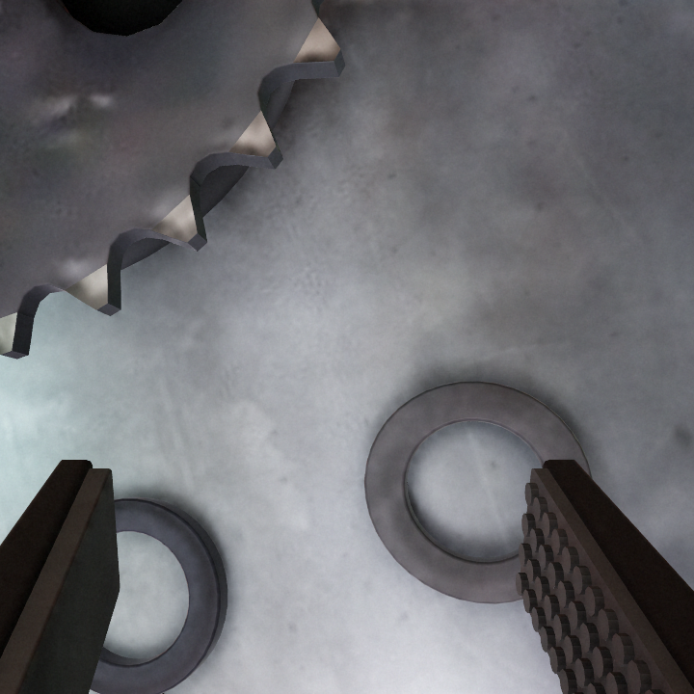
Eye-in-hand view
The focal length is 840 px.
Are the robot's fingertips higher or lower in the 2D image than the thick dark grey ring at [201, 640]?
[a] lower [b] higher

[b]

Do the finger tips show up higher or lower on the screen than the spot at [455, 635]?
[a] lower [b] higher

[b]

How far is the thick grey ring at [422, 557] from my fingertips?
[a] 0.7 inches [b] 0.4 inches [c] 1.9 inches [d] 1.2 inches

[c]

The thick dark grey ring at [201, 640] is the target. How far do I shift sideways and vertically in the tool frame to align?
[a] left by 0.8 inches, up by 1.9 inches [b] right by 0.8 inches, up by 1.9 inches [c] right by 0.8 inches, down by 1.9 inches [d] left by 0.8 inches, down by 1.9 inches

[d]

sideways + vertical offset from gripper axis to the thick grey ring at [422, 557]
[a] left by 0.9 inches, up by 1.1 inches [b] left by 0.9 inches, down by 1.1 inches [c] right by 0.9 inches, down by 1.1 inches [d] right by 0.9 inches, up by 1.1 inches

[c]

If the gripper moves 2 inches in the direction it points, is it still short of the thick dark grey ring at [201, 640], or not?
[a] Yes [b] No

[b]

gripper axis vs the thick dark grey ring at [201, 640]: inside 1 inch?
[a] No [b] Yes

[a]

